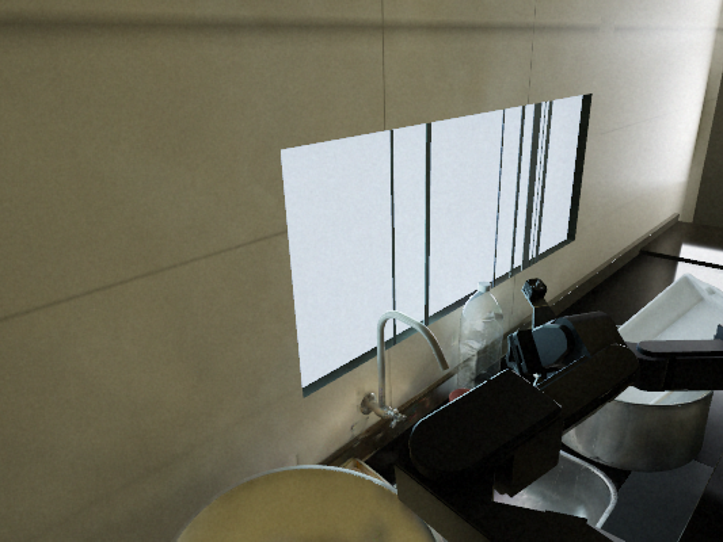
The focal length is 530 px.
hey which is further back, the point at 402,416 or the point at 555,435 point at 402,416
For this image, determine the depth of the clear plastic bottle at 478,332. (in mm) 1302
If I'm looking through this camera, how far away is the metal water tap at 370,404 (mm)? 1186
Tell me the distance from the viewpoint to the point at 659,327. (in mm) 1329
